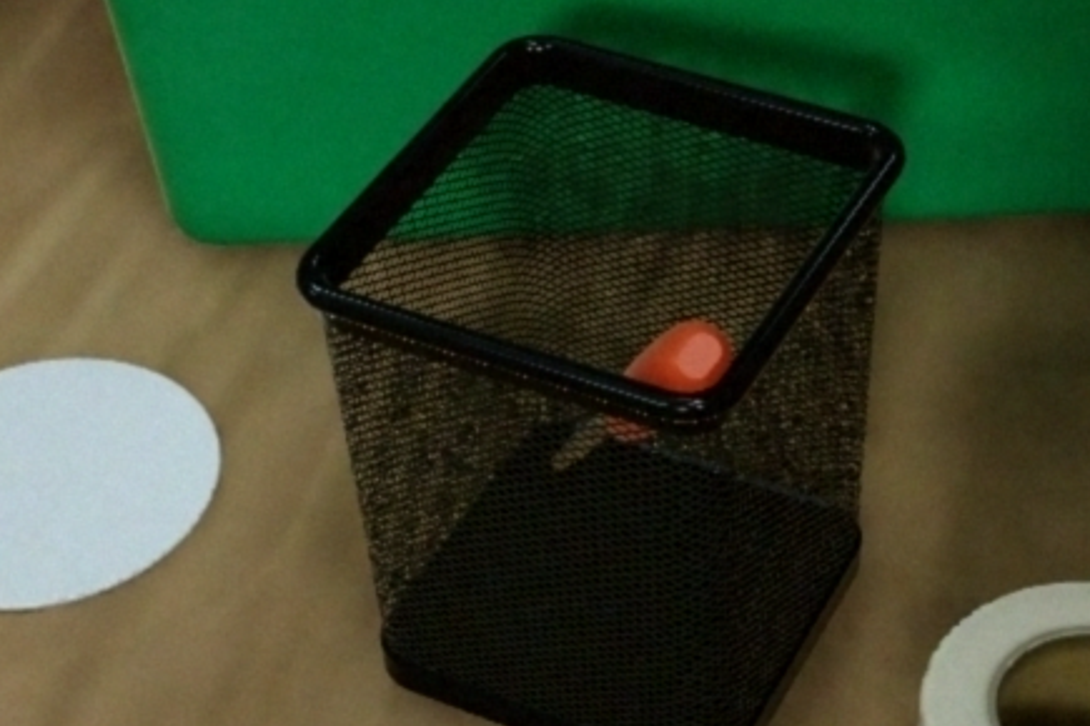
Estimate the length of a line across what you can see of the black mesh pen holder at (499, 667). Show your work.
Physical span ≈ 12.1 cm
Edge pixels: (497, 723), (672, 65)
Span in the image = √((672 - 497)² + (723 - 65)²) = 681 px
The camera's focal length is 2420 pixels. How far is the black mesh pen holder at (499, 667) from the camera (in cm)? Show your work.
Depth = focal length · physical span / span in the image = 2420 · 12.1 / 681 = 43.0 cm
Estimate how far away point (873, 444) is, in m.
0.489
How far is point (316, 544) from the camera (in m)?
0.479
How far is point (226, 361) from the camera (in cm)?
52.2
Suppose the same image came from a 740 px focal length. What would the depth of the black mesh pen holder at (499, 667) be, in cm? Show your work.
Depth = focal length · physical span / span in the image = 740 · 12.1 / 681 = 13.1 cm
